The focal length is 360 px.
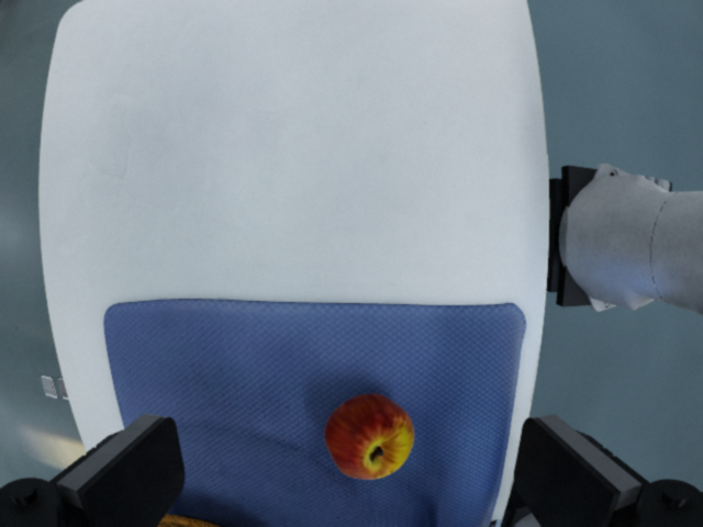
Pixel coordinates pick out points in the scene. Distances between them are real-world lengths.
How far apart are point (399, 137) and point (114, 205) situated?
0.282 meters

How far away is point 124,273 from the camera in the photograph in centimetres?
31.4

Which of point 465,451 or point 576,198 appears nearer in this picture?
point 465,451

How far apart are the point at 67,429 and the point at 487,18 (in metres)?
1.966

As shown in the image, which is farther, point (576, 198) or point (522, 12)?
point (576, 198)

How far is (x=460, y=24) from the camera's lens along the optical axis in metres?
0.286

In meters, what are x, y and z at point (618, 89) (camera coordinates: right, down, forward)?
(1.028, -0.669, 1.015)

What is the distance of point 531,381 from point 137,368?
0.411m

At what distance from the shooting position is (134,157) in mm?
300

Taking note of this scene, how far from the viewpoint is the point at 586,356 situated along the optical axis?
1149 millimetres

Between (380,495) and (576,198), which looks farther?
(576,198)

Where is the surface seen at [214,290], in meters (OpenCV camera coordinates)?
(-0.126, 0.025, 0.318)

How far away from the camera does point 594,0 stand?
0.961 meters

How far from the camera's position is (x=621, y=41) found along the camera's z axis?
984 millimetres

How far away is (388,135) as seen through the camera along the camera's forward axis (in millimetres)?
301

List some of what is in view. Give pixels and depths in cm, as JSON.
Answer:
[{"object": "apple", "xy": [370, 451], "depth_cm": 25.9}]

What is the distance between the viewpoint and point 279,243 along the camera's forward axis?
0.313 m

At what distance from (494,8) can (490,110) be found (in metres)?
0.118
